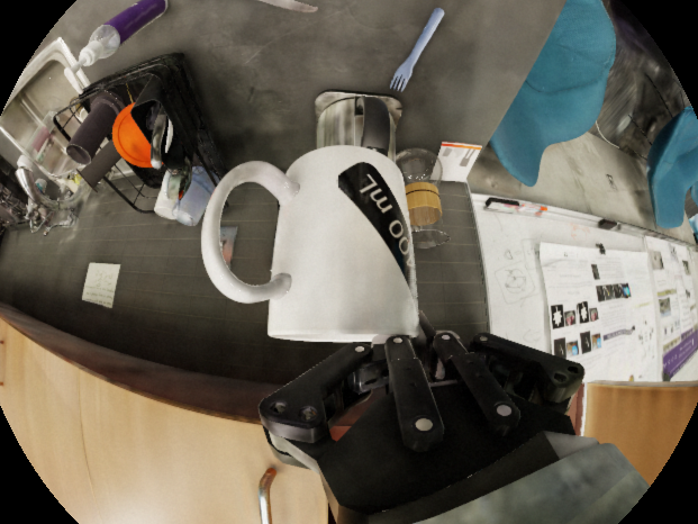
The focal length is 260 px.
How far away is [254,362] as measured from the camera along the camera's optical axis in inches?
19.18

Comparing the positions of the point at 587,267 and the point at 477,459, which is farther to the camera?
the point at 587,267

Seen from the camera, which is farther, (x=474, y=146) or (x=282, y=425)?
(x=474, y=146)

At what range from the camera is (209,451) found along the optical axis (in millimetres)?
180

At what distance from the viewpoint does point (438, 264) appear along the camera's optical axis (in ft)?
1.88

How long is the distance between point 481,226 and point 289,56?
0.74m

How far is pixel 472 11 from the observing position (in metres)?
0.23

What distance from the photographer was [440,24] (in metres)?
0.26

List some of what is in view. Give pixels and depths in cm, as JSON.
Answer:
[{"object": "white mug", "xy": [322, 280], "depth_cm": 11.3}, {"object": "black dish rack", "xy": [134, 77], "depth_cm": 20.5}]

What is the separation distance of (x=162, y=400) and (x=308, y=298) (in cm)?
23.8

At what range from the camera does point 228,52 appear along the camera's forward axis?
0.993 feet

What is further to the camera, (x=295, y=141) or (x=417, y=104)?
(x=295, y=141)

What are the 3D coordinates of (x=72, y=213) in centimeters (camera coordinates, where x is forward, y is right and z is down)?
(44.5, -82.2, -14.4)

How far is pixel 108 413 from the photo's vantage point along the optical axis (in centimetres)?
17.6

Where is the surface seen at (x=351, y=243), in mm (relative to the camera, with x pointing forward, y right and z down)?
(118, 1, -8)

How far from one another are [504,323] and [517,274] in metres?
0.17

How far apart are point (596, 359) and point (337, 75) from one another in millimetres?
1206

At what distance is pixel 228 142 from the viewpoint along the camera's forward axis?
51.6 centimetres
